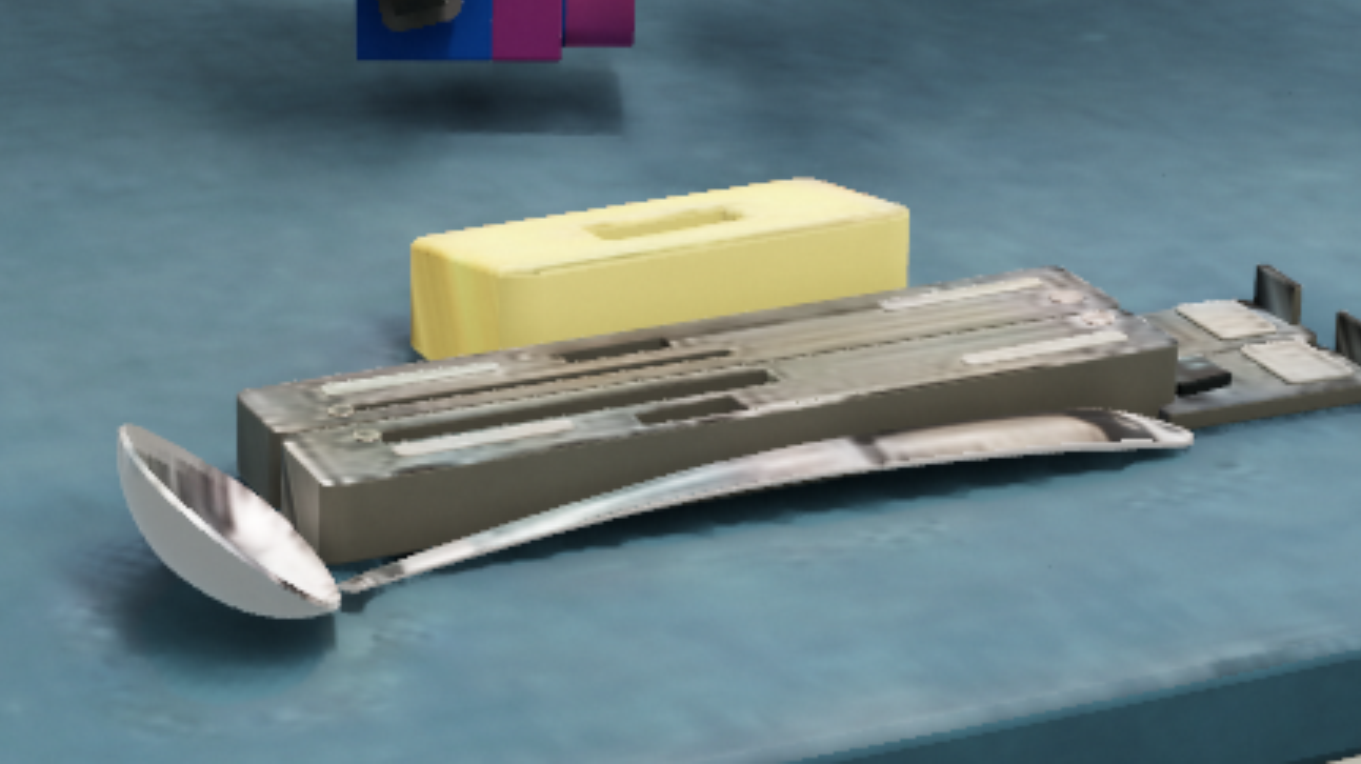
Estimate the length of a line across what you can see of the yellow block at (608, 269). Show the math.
True span: about 12.4 cm
Opposite edges: (411, 300), (909, 224)
Span in pixels = sqrt((909 - 411)^2 + (300 - 224)^2) = 504 px
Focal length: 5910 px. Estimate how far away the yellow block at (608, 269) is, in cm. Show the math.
Depth = focal length * true span / span in pixels = 5910 * 12.4 / 504 = 145.4 cm
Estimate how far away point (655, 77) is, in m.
1.66
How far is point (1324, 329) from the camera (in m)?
1.49
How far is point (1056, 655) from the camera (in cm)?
129.9
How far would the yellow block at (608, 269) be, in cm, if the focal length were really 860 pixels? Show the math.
Depth = focal length * true span / span in pixels = 860 * 12.4 / 504 = 21.2 cm
